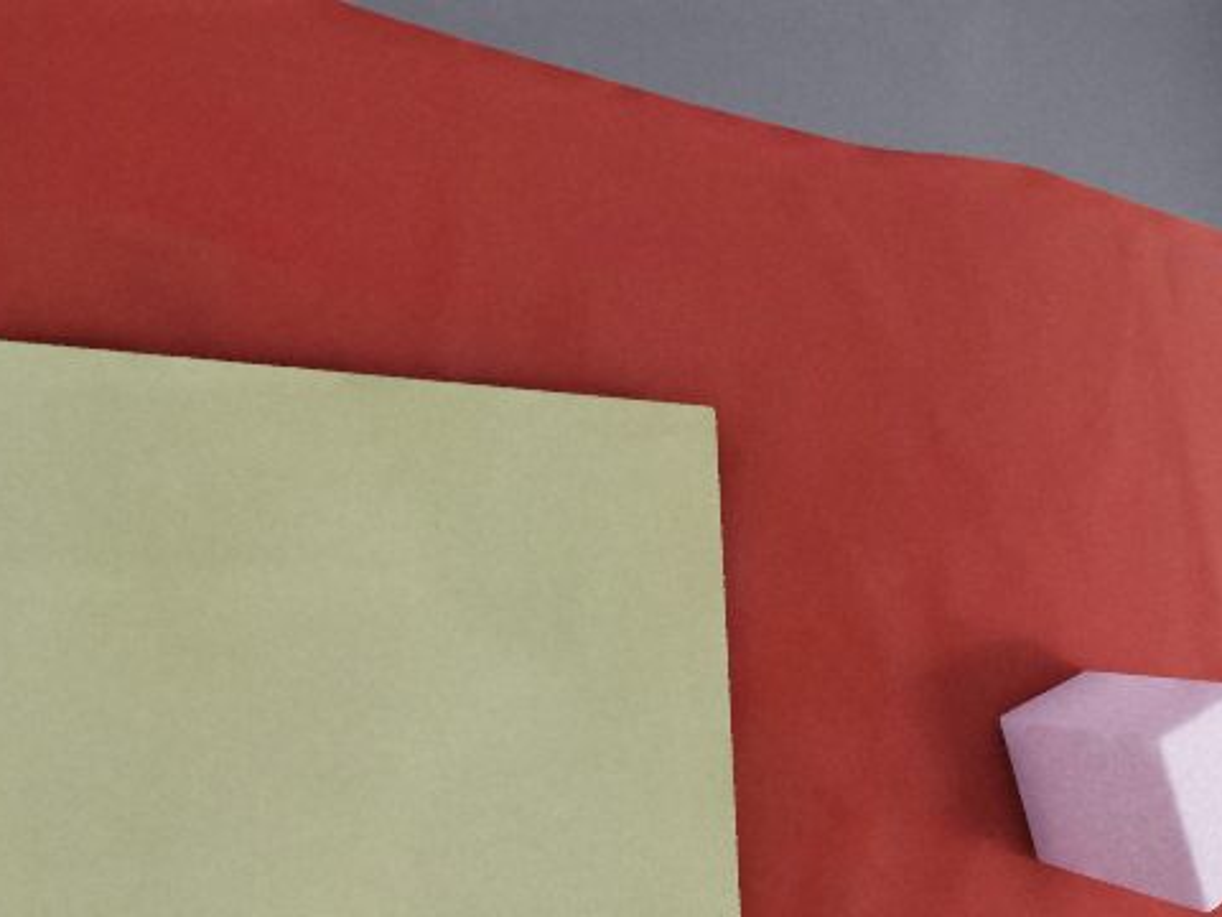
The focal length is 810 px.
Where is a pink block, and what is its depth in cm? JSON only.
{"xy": [1167, 826], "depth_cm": 26.8}
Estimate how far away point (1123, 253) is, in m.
0.400
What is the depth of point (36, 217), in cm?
20.4
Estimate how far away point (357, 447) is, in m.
0.208
